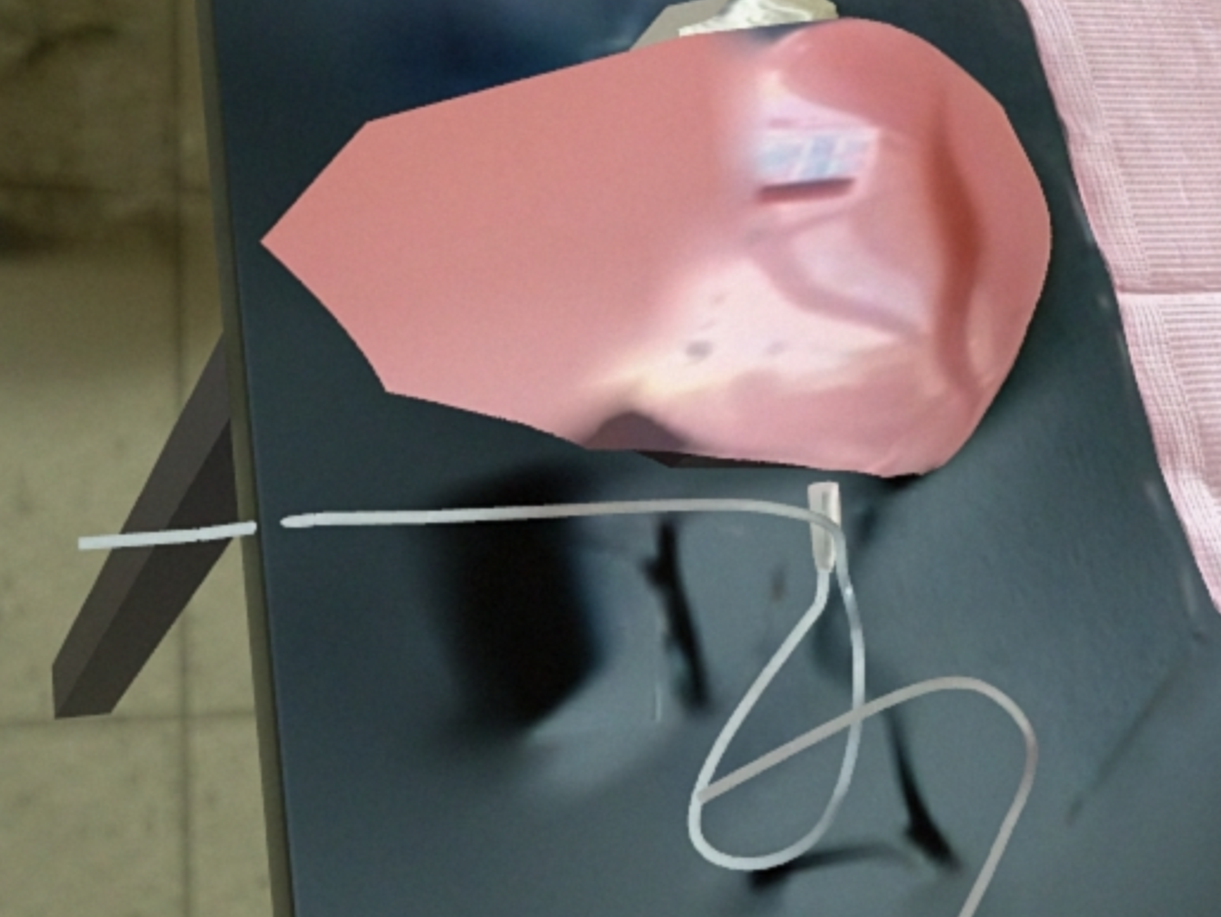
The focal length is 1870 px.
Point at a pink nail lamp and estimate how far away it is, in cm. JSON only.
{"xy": [846, 162], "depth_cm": 65.5}
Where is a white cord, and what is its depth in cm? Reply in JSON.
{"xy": [1029, 742], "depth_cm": 66.3}
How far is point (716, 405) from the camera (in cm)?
63.5
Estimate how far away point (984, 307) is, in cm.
66.4
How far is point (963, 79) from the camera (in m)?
0.693
